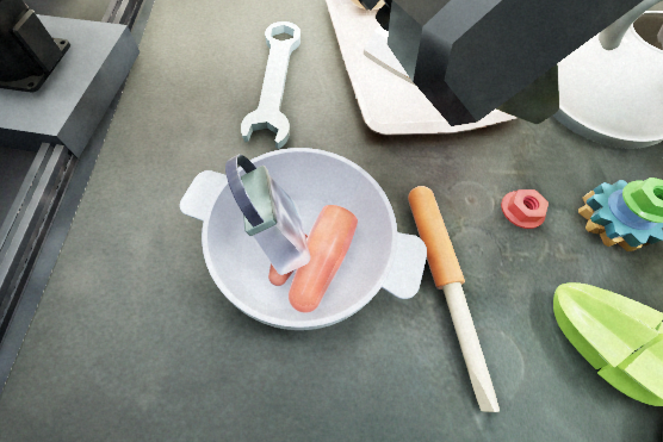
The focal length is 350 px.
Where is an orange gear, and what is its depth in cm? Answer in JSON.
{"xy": [587, 210], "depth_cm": 27.1}
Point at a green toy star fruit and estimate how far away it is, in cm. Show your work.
Pixel: (605, 338)
Opposite edges: (587, 360), (615, 293)
Size in pixels = √((615 - 587)² + (360 - 293)²) = 73 px
True size ≈ 4.7 cm
Depth = focal length × true size / size in pixels = 350 × 4.7 / 73 = 22.5 cm
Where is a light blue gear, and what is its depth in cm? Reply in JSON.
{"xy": [642, 236], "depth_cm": 25.0}
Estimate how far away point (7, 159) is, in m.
0.31
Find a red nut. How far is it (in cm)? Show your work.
Pixel: (531, 197)
Opposite edges: (511, 222), (539, 194)
Size in pixels = √((539 - 511)² + (222 - 194)²) = 40 px
True size ≈ 3.1 cm
Depth = focal length × true size / size in pixels = 350 × 3.1 / 40 = 27.1 cm
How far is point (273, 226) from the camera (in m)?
0.20
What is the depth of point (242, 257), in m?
0.25
